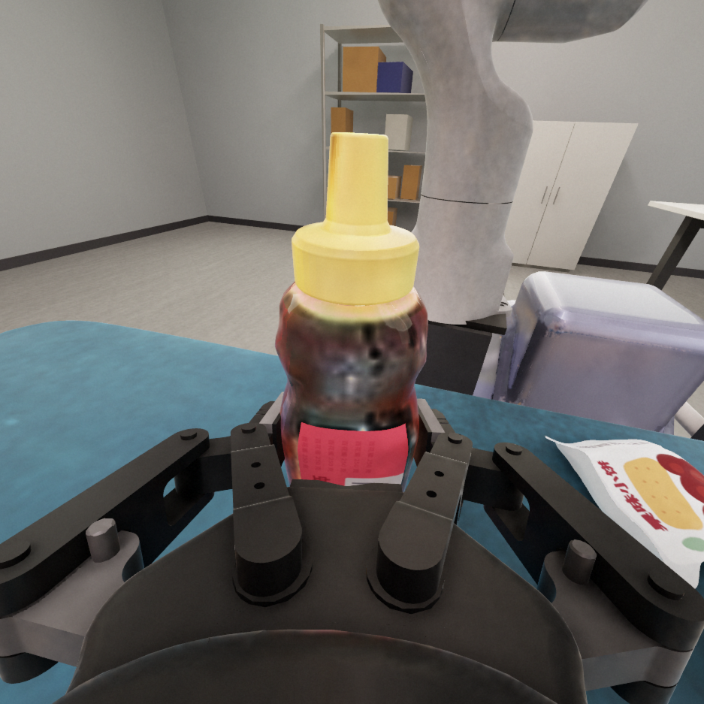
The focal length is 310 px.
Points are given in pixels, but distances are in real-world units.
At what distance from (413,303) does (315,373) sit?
0.038 m

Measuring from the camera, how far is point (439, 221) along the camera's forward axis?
36.5cm

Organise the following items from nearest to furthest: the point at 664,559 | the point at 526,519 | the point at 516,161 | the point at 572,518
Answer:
the point at 572,518
the point at 526,519
the point at 664,559
the point at 516,161

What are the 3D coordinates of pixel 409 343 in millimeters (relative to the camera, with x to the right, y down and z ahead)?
(18, -2, 94)

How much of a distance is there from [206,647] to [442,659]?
20mm

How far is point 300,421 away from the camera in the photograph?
0.114m

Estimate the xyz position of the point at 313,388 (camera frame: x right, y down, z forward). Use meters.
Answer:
(-0.013, 0.012, 0.103)

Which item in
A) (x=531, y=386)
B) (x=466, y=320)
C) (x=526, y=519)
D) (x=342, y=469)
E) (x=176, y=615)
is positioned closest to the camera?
(x=176, y=615)

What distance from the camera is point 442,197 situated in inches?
13.89

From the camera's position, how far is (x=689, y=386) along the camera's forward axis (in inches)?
14.59

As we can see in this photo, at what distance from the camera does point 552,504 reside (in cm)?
7.7

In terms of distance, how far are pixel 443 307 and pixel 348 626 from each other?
1.253 feet

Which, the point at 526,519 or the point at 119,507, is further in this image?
the point at 526,519

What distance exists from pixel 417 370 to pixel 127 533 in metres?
0.090

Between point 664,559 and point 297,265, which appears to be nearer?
point 297,265

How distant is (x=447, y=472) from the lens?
0.264 ft

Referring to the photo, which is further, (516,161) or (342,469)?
(516,161)

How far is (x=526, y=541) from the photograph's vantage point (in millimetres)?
85

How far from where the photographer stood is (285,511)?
0.204 ft

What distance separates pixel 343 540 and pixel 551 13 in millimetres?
437

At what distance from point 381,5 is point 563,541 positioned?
0.447 meters

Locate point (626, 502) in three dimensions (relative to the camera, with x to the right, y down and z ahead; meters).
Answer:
(0.161, 0.088, 0.173)

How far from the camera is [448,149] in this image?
33.0 centimetres
